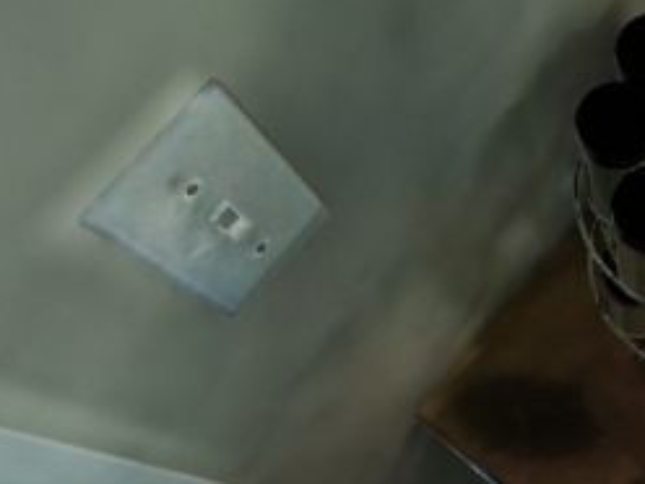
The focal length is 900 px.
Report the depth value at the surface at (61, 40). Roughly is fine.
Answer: 12 in
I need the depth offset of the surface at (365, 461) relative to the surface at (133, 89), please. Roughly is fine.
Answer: 13 in
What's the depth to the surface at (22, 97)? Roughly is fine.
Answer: 12 in
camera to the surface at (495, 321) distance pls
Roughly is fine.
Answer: 27 in
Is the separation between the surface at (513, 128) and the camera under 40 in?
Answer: Yes
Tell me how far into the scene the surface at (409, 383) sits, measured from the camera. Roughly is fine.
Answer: 25 in
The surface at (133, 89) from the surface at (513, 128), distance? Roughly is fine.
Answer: 10 in
